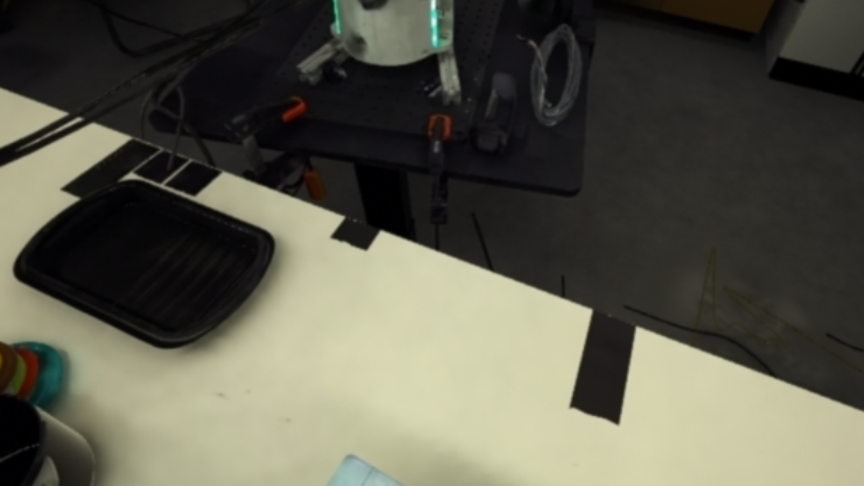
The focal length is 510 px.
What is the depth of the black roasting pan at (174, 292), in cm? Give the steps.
Physical size ≈ 16.6 cm
Opposite edges: (111, 326), (176, 193)
Size in pixels = √((176 − 111)² + (326 − 193)²) = 148 px
Distance from the camera = focal length × physical size ÷ size in pixels = 510 × 16.6 ÷ 148 = 57.2 cm
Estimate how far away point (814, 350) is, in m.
1.414
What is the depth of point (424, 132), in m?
0.702
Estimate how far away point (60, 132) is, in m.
0.262
